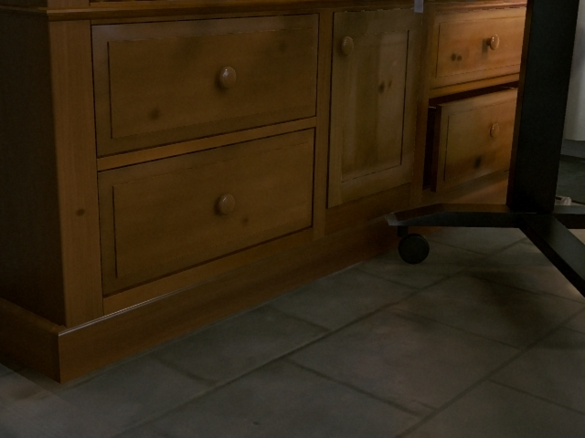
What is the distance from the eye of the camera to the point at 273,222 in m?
1.791

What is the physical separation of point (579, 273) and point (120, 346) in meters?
0.858

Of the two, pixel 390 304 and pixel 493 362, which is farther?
pixel 390 304

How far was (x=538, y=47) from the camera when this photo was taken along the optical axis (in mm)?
1889

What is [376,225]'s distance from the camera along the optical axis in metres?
2.085

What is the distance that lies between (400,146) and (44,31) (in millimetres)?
1038

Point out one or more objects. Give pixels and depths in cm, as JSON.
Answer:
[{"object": "dresser drawer", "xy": [500, 49], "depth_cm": 239.9}, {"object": "cabinet door", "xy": [373, 59], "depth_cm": 195.0}]

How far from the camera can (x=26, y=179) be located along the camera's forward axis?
1.424 meters

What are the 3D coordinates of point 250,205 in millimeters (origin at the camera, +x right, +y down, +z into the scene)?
(-84, -27, 1726)

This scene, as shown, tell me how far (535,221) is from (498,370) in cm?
50.9

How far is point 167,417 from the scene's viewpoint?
134.9cm

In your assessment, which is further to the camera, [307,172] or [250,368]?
[307,172]

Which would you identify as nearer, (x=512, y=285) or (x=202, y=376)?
(x=202, y=376)

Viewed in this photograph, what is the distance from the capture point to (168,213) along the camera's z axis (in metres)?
1.558

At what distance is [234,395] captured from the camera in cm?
142.2

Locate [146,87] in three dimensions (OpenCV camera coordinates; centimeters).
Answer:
(-24.7, -22.4, 145.5)

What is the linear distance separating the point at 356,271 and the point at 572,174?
1.271 m

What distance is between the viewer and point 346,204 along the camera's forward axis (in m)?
1.987
